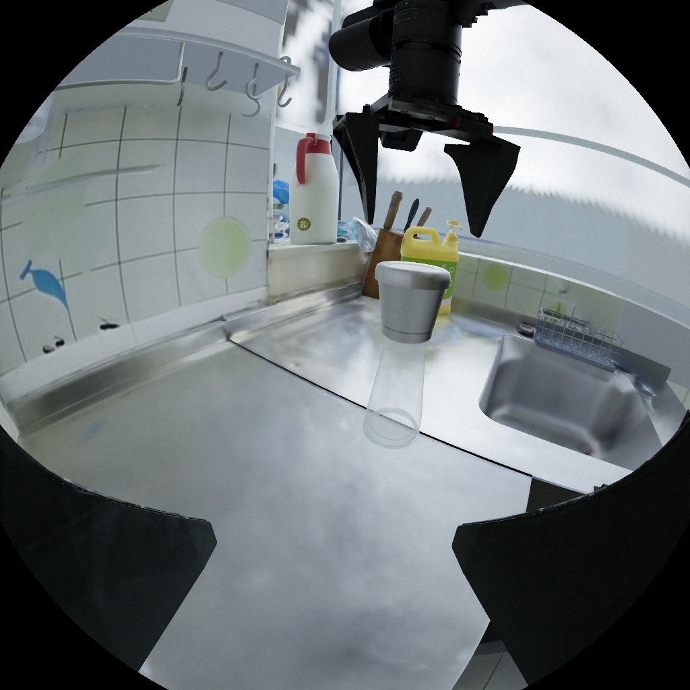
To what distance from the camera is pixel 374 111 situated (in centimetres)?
16.0

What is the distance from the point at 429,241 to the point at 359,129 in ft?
1.734

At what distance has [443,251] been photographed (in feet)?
1.957

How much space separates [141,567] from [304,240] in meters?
0.690

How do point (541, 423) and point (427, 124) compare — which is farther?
point (541, 423)

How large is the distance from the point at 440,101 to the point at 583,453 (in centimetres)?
74.7

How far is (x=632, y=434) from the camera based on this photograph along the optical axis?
285 mm

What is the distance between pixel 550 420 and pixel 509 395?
0.476ft

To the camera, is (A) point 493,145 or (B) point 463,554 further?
(A) point 493,145

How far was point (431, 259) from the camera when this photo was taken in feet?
1.969

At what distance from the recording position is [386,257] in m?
0.726

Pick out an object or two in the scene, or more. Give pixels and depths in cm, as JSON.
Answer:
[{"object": "clear plastic bag", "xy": [368, 238], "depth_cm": 70.9}, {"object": "wire rack", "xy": [577, 354], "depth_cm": 47.4}, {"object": "white thermos", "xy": [321, 218], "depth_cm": 62.1}, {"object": "lidded container", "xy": [397, 272], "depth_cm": 19.2}]

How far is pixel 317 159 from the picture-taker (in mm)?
559

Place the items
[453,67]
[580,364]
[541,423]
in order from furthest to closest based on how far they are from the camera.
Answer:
[541,423] → [580,364] → [453,67]

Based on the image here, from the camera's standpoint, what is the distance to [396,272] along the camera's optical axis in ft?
0.632

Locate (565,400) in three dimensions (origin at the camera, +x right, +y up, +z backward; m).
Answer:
(0.567, -0.143, -0.514)

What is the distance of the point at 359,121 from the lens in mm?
123

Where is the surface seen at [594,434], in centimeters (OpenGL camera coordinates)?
(64.1, -23.1, -44.3)
